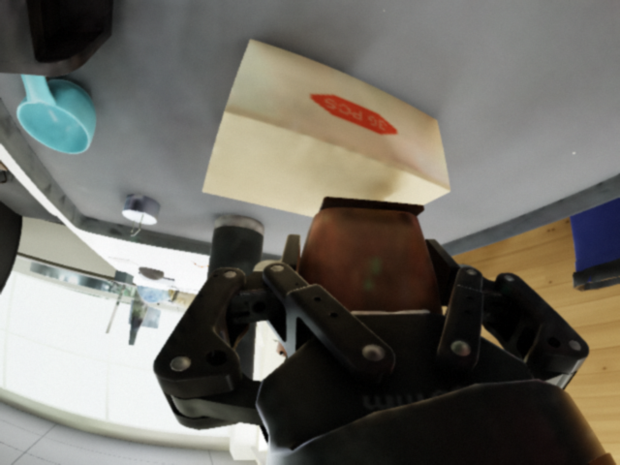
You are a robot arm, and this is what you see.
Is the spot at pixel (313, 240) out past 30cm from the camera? no
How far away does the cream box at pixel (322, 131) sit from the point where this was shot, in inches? 5.2
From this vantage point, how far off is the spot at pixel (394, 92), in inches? 6.4
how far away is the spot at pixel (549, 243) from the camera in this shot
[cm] 135.6
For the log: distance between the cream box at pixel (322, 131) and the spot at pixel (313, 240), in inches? 2.1
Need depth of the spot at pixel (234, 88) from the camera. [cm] 11.8
